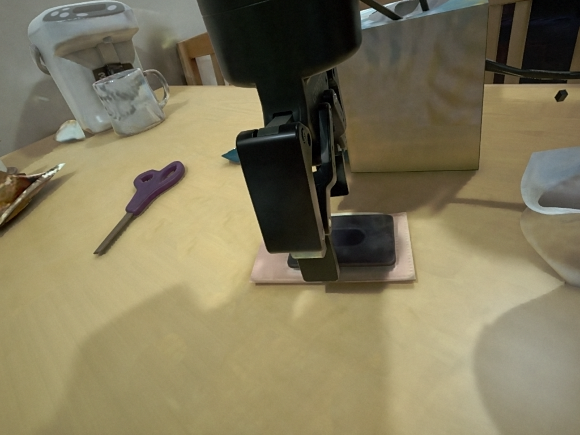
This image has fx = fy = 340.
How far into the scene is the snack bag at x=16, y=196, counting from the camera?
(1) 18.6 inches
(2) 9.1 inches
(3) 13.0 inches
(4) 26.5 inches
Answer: (1) 18.6 inches
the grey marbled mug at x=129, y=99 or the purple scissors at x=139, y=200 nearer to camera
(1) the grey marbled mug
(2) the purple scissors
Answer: (2) the purple scissors
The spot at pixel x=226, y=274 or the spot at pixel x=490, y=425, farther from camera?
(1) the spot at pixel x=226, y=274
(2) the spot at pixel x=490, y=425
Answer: (1) the spot at pixel x=226, y=274
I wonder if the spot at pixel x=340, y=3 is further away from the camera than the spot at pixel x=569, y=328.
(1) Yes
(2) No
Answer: (2) No
